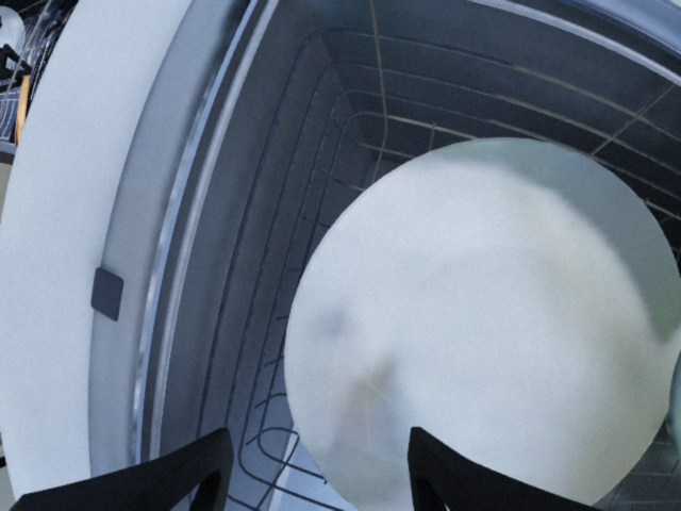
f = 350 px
farther object (the sink dish rack @ x=153, y=170 | the spot at pixel x=655, y=171) - The spot at pixel x=655, y=171
the spot at pixel x=359, y=53 range from camera - 131 millimeters
depth to the spot at pixel x=166, y=435 - 99 millimeters
